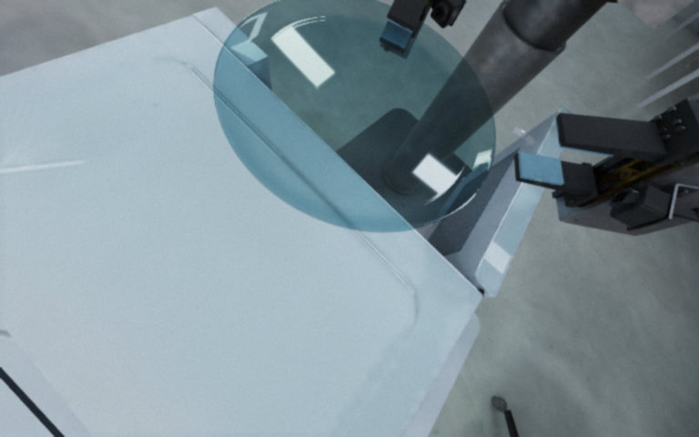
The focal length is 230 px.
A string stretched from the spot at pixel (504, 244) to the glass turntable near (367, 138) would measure 19.5 cm.
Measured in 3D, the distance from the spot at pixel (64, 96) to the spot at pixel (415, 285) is 35.4 cm.
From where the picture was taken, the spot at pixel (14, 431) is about 30.4 cm away.
